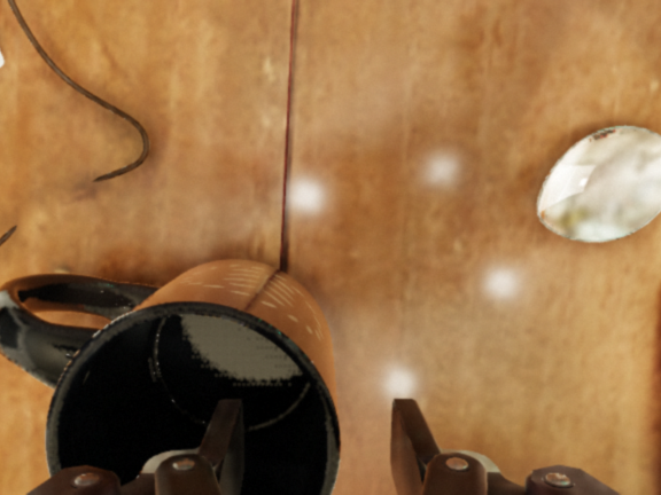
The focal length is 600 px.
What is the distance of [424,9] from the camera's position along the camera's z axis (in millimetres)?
248

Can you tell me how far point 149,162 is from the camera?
0.25 m

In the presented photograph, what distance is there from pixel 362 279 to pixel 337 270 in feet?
0.04

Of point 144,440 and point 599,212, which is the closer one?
point 144,440

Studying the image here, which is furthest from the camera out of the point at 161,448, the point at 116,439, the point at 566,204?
the point at 566,204

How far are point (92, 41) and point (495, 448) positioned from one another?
24.6 centimetres

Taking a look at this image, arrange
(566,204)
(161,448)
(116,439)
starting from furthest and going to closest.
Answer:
(566,204)
(161,448)
(116,439)

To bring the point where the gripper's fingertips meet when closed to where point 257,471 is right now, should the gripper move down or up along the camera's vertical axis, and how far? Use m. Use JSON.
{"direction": "down", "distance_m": 0.032}

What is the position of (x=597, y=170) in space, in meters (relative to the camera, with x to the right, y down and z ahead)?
(0.110, -0.032, 0.252)

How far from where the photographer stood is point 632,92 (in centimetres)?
25.4

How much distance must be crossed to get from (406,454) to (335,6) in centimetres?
18.1

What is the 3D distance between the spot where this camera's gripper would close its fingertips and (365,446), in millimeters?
106

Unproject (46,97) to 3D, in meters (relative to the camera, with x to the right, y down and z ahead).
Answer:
(-0.119, -0.063, 0.249)

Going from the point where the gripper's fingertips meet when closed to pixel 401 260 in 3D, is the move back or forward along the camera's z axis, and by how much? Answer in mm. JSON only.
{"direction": "forward", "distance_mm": 88}

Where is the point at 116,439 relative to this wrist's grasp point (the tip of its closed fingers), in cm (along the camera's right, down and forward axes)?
(-7.0, 1.5, 3.4)

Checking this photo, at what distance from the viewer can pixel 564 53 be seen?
0.25 metres

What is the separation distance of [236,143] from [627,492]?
230 millimetres

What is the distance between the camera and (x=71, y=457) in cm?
17.4

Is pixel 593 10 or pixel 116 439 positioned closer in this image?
pixel 116 439

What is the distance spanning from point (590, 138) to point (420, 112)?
67mm

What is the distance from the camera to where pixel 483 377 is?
266 millimetres

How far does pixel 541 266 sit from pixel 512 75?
0.08 meters

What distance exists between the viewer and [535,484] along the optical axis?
0.12m

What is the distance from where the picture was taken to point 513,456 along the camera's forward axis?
0.888 feet

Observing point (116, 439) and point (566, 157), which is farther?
point (566, 157)

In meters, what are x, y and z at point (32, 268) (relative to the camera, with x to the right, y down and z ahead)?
(-0.129, 0.009, 0.257)

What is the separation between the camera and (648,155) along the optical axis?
0.25 m
